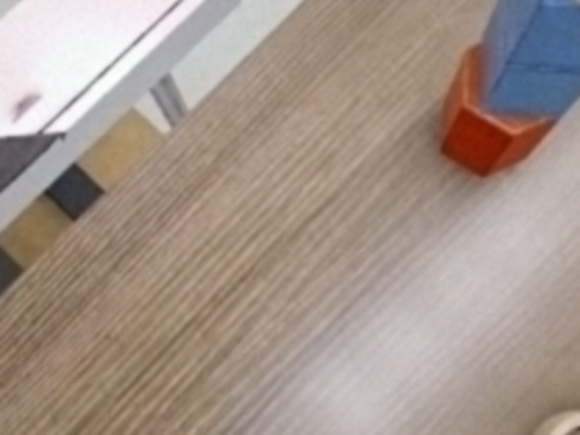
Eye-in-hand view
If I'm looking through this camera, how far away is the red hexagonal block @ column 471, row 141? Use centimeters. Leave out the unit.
21.8
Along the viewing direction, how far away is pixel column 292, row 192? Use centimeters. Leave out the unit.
24.0
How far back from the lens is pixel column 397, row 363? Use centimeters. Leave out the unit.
21.5
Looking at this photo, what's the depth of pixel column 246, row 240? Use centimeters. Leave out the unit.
23.5
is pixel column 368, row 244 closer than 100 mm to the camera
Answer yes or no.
No.
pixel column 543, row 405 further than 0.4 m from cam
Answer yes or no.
No.
